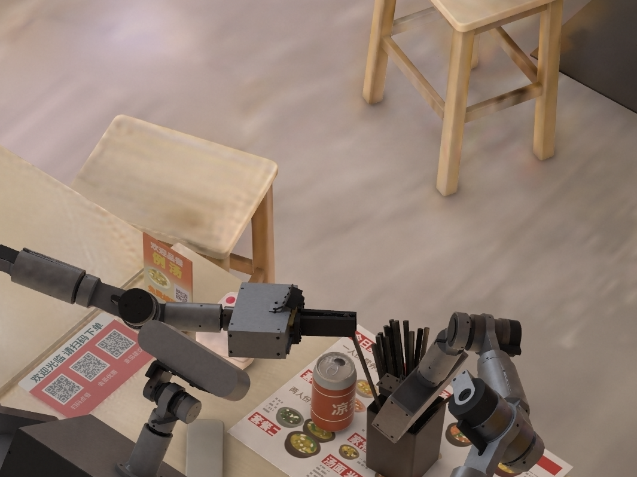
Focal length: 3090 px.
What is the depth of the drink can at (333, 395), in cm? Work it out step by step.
True span: about 12.3 cm
Edges: (331, 431), (336, 352)
Apparent span = sqrt((336 - 331)^2 + (431 - 352)^2) = 79 px
Distance = focal length * true span / apparent span = 3090 * 12.3 / 79 = 481.1 cm
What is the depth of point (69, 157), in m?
6.075
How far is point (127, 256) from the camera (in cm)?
485.7
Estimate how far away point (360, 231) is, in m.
5.955
